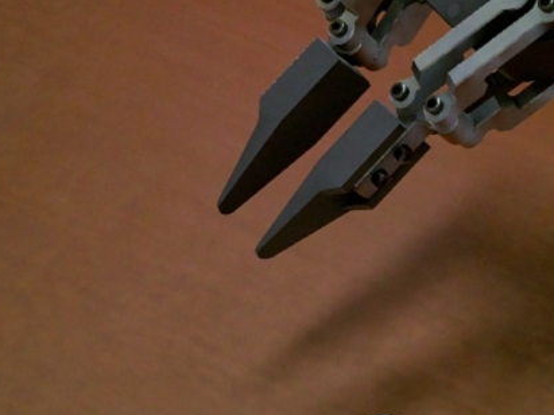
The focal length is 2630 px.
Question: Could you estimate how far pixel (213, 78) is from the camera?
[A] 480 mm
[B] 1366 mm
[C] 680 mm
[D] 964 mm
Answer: [D] 964 mm

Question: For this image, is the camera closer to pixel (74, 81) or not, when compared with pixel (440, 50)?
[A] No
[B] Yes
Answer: [A] No

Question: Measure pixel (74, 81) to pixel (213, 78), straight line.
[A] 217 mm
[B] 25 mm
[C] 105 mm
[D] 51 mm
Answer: [D] 51 mm

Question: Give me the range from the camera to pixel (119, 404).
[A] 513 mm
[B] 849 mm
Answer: [B] 849 mm

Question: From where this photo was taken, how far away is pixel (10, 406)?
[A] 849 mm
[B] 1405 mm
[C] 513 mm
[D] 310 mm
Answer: [A] 849 mm

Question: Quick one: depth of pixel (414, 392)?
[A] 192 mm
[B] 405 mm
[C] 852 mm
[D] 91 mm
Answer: [C] 852 mm

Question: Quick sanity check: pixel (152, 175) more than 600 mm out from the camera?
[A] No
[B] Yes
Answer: [B] Yes

